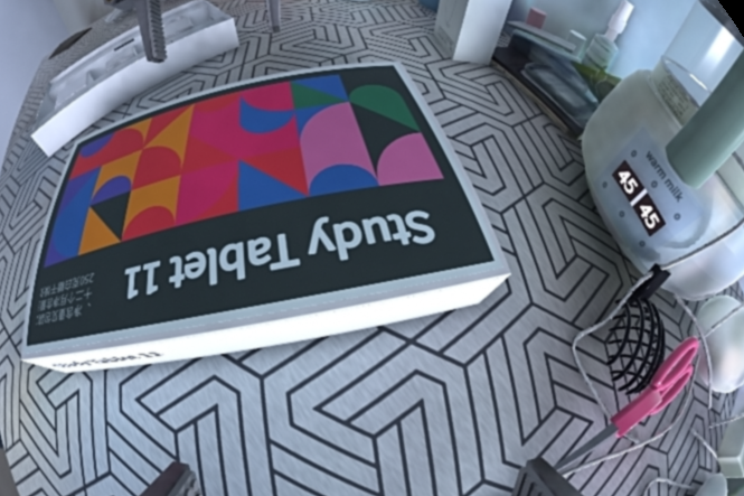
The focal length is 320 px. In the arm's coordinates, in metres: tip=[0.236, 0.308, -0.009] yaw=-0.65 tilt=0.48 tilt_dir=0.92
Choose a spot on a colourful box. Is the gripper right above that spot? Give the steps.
Colourful box: at (326, 169)
Spot straight below the gripper: (354, 453)
Offset right in the image ≈ -0.015 m
Offset up in the image ≈ 0.128 m
Image right, in the arm's axes = (cos(yaw), sin(yaw)) = (cos(-0.65), sin(-0.65)) = (0.796, -0.605)
Image up, in the arm's axes = (-sin(yaw), cos(yaw)) = (0.605, 0.796)
Move = offset right × image right + offset up × image up = -0.015 × (0.796, -0.605) + 0.128 × (0.605, 0.796) = (0.065, 0.111) m
Goal = tip + move = (0.236, 0.308) + (0.065, 0.111) = (0.301, 0.419) m
Distance to move = √(0.065² + 0.111²) = 0.129 m
Lined up (within 0.02 m)? 0.129 ≥ 0.02, so no
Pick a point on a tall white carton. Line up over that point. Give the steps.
Tall white carton: at (471, 17)
Spot straight below the gripper: (354, 453)
Offset right in the image ≈ 0.111 m
Offset up in the image ≈ 0.333 m
Image right, in the arm's axes = (cos(yaw), sin(yaw)) = (cos(-0.65), sin(-0.65)) = (0.796, -0.605)
Image up, in the arm's axes = (-sin(yaw), cos(yaw)) = (0.605, 0.796)
Move = offset right × image right + offset up × image up = 0.111 × (0.796, -0.605) + 0.333 × (0.605, 0.796) = (0.290, 0.198) m
Goal = tip + move = (0.236, 0.308) + (0.290, 0.198) = (0.526, 0.506) m
Distance to move = √(0.290² + 0.198²) = 0.351 m
Lined up to begin with (within 0.02 m)? 0.351 ≥ 0.02, so no
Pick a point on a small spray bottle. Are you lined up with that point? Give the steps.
Small spray bottle: at (597, 52)
Spot straight below the gripper: (354, 453)
Offset right in the image ≈ 0.262 m
Offset up in the image ≈ 0.328 m
Image right, in the arm's axes = (cos(yaw), sin(yaw)) = (cos(-0.65), sin(-0.65)) = (0.796, -0.605)
Image up, in the arm's axes = (-sin(yaw), cos(yaw)) = (0.605, 0.796)
Move = offset right × image right + offset up × image up = 0.262 × (0.796, -0.605) + 0.328 × (0.605, 0.796) = (0.407, 0.103) m
Goal = tip + move = (0.236, 0.308) + (0.407, 0.103) = (0.643, 0.411) m
Distance to move = √(0.407² + 0.103²) = 0.420 m
Lined up (within 0.02 m)? 0.420 ≥ 0.02, so no
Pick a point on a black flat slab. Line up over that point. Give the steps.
Black flat slab: at (516, 61)
Spot straight below the gripper: (354, 453)
Offset right in the image ≈ 0.179 m
Offset up in the image ≈ 0.345 m
Image right, in the arm's axes = (cos(yaw), sin(yaw)) = (cos(-0.65), sin(-0.65)) = (0.796, -0.605)
Image up, in the arm's axes = (-sin(yaw), cos(yaw)) = (0.605, 0.796)
Move = offset right × image right + offset up × image up = 0.179 × (0.796, -0.605) + 0.345 × (0.605, 0.796) = (0.351, 0.166) m
Goal = tip + move = (0.236, 0.308) + (0.351, 0.166) = (0.587, 0.474) m
Distance to move = √(0.351² + 0.166²) = 0.388 m
Lined up to begin with (within 0.02 m)? 0.388 ≥ 0.02, so no
